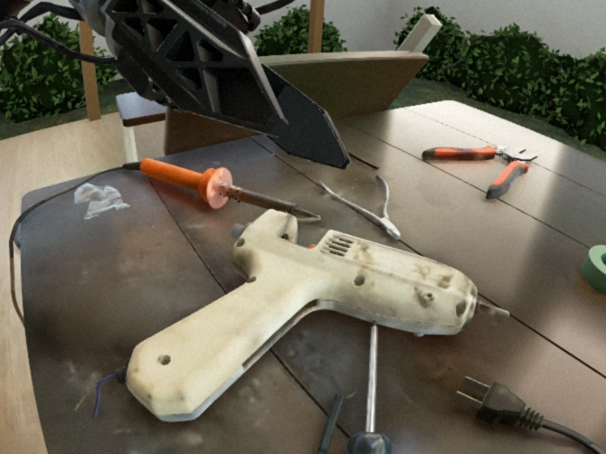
distance the orange soldering iron seen at (205, 184) to the surface at (324, 430) (centimeters)	23.1
distance the surface at (456, 318) to the surface at (135, 80) (centimeters)	20.9
distance the surface at (369, 100) to the surface at (194, 4) (centimeters)	49.5
distance the surface at (86, 182) to the surface at (418, 293) (centimeters)	34.3
farther one between the surface at (456, 318) and the surface at (194, 4)	surface at (456, 318)
the surface at (369, 100) depth from viewpoint (centimeters)	56.9
